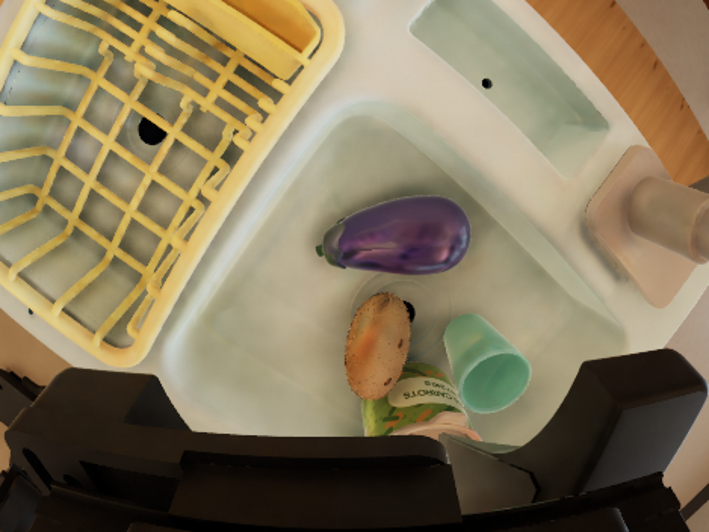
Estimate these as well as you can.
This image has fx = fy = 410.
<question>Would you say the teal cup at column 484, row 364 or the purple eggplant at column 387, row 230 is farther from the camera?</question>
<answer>The teal cup sits farther back.</answer>
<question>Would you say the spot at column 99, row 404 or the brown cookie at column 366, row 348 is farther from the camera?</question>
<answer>The brown cookie at column 366, row 348 sits farther back.</answer>
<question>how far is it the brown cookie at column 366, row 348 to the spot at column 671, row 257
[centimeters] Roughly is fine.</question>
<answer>17 centimeters</answer>
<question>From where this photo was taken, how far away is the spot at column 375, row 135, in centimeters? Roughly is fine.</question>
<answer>Close to 20 centimeters.</answer>
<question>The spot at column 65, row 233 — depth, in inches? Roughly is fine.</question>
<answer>8 inches.</answer>
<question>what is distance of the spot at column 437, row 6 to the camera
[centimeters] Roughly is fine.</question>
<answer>It's roughly 16 centimeters from the lens.</answer>
